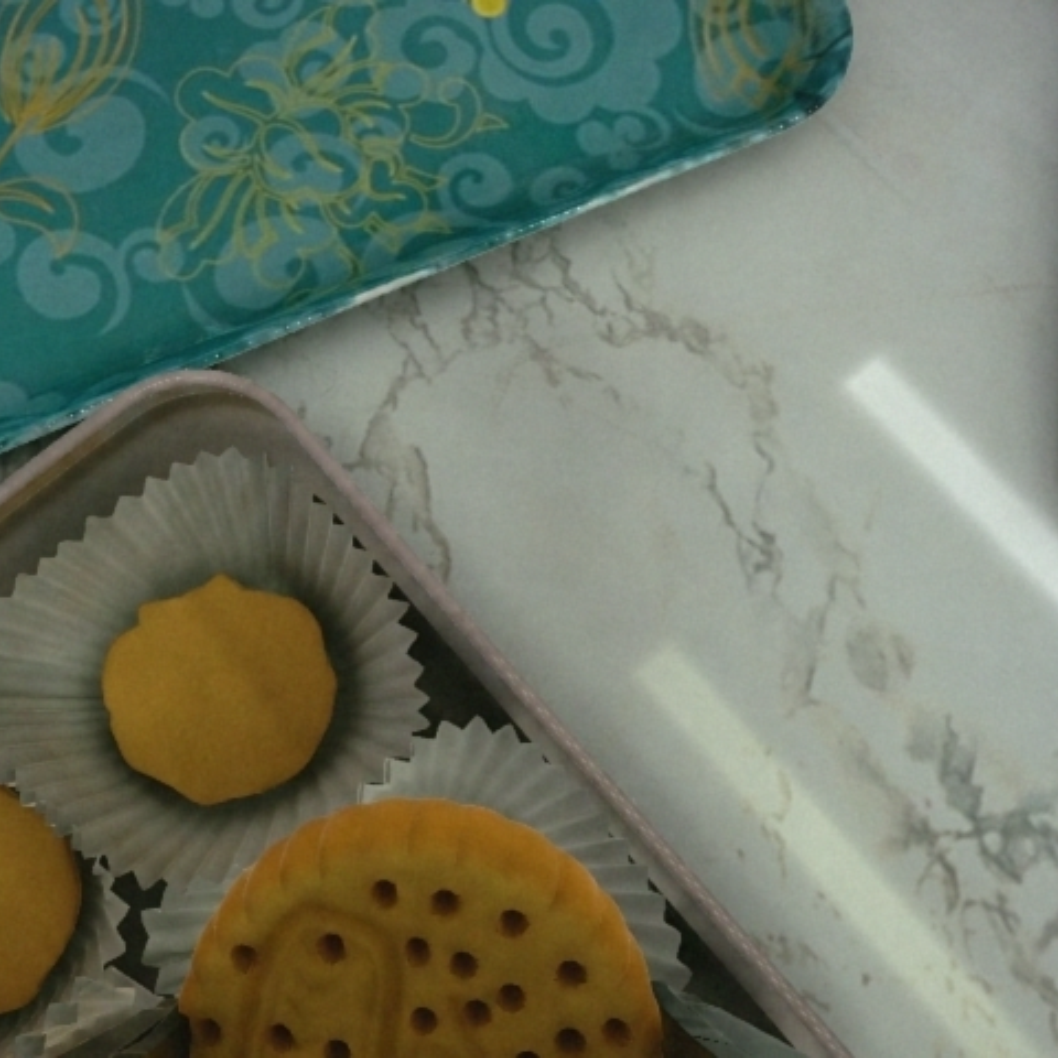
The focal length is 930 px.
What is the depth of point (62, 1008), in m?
0.140
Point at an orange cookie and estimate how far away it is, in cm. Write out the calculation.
Position in the image: (239, 728)
Opposite edges: (112, 731), (323, 651)
Size in the image = √((323 - 112)² + (731 - 651)²) = 226 px
Physical size ≈ 4.1 cm
Distance from the camera = focal length · physical size / size in the image = 930 · 4.1 / 226 = 16.9 cm
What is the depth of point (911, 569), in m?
0.190
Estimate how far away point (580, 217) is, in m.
0.210
